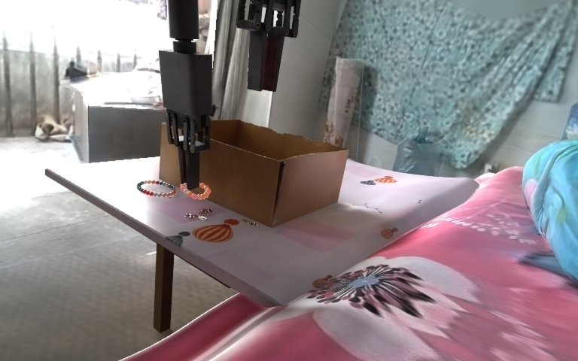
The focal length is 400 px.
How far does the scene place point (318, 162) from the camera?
0.729m

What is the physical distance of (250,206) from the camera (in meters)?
0.683

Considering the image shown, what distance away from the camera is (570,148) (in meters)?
0.701

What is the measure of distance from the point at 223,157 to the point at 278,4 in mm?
279

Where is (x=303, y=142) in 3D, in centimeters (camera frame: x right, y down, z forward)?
(3.1, -8.1, 86.6)

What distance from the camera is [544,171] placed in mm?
745

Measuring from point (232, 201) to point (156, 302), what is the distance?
1.503 feet

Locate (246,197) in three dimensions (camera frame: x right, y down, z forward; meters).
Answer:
(-0.072, 0.029, 0.685)

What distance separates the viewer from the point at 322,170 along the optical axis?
2.448 feet

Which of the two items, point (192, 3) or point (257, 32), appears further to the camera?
point (192, 3)

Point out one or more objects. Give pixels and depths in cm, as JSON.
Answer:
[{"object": "multicolour bead bracelet", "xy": [145, 182], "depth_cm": 78.5}, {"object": "brown cardboard box", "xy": [245, 156], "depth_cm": 66.8}]

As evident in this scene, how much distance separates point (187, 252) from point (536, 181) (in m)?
0.656

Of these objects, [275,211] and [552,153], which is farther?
[552,153]

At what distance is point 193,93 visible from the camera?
625mm

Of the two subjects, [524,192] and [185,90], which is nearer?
[185,90]

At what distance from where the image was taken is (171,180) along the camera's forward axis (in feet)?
2.647

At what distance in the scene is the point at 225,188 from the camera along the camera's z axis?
0.713m
